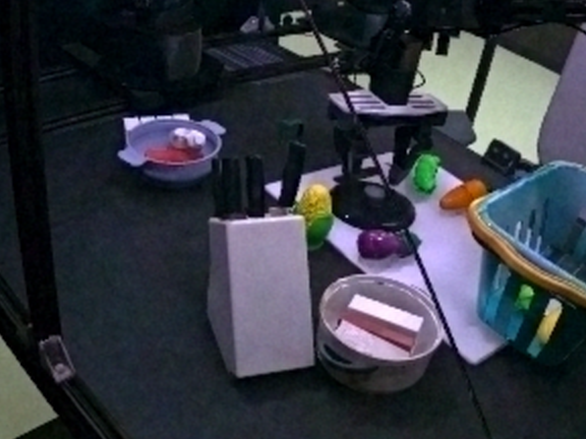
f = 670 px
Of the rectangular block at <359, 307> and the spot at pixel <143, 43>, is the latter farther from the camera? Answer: yes
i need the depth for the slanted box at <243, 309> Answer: 56.5 centimeters
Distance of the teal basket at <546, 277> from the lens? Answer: 56.3 centimeters
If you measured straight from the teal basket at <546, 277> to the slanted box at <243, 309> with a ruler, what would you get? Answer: 26.7 centimeters
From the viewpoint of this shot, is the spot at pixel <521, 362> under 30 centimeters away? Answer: no
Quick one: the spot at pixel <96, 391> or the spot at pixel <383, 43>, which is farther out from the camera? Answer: the spot at pixel <383, 43>
